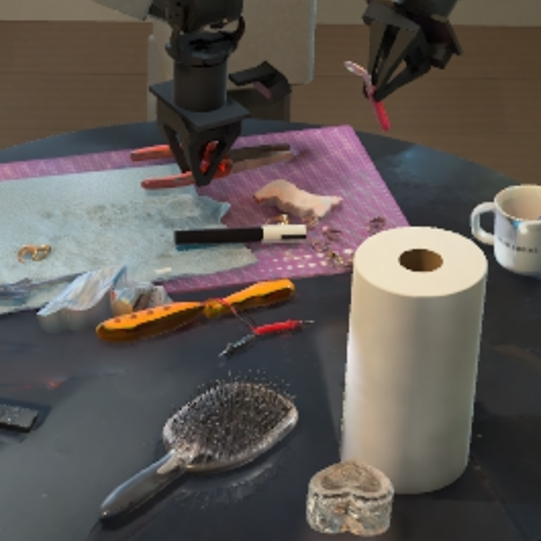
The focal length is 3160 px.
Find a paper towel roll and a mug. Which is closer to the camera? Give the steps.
Paper towel roll: pixel (439, 337), depth ≈ 292.1 cm
Mug: pixel (517, 227), depth ≈ 332.6 cm
Comparison: 292.1 < 332.6
Closer: paper towel roll
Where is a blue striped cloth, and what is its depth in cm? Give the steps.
Position in the image: (107, 301)
Opposite edges: (36, 315), (150, 281)
Apparent size = √((150 - 36)² + (315 - 281)²) = 119 px
Real size ≈ 12.5 cm
Depth = focal length · real size / apparent size = 3160 · 12.5 / 119 = 331.9 cm
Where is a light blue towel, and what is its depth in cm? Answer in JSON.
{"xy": [76, 213], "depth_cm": 343.0}
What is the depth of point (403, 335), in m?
2.918
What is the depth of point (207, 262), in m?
3.349
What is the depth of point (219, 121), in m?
3.299
